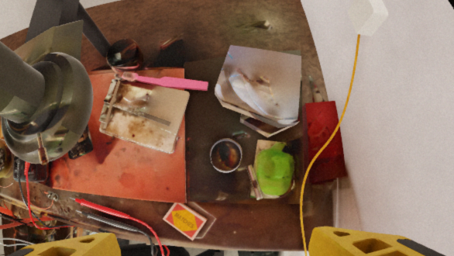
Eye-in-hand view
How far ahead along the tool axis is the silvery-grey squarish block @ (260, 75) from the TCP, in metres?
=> 0.255
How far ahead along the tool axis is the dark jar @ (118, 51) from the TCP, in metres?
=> 0.311
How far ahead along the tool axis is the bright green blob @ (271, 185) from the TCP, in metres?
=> 0.194
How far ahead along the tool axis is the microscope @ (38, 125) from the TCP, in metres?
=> 0.077
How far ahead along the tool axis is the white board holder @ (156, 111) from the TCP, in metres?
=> 0.259
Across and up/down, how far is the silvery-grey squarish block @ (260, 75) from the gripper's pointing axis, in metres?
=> 0.067 right, 0.044 up
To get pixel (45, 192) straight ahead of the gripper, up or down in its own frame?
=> down
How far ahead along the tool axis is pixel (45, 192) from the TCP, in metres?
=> 0.222
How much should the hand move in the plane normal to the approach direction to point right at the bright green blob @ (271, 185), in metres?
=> 0.079 right, 0.088 down
